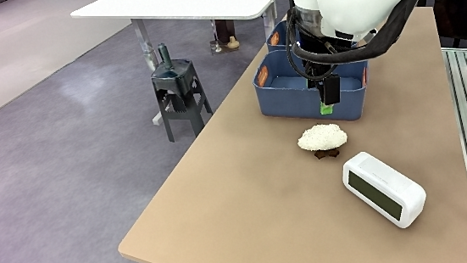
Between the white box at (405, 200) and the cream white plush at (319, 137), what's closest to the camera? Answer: The white box.
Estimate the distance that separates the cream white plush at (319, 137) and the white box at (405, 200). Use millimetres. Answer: ~226 millimetres.
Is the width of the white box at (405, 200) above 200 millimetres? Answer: No.
